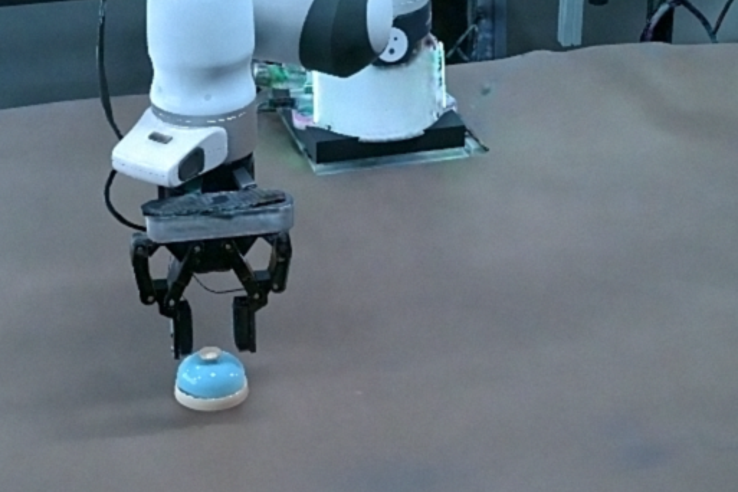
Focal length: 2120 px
will need to grip the blue bell, how wide is it
Report lengths in m.
0.06 m
How far does the camera sit from the blue bell (m)?
1.86 m
